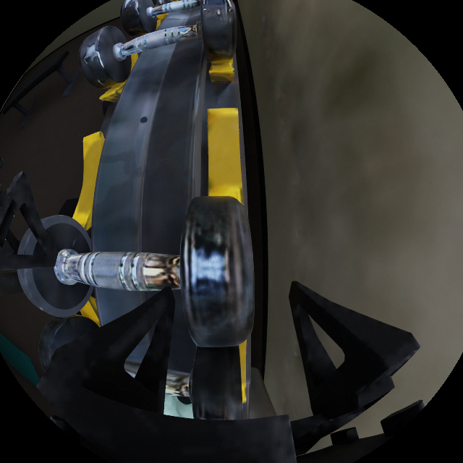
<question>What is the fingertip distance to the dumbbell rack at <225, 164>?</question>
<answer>0.152 metres</answer>
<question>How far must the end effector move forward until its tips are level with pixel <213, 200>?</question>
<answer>0.025 metres</answer>
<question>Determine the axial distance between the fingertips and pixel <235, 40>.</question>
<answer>0.167 metres</answer>
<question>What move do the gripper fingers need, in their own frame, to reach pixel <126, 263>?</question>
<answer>0.078 metres left, 0.006 metres up, 0.021 metres forward</answer>
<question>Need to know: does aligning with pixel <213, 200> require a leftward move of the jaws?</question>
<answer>yes</answer>
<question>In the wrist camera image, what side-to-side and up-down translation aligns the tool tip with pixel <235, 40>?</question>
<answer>0.010 metres right, 0.256 metres up</answer>
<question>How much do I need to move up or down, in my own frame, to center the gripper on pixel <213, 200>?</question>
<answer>0.050 metres up</answer>
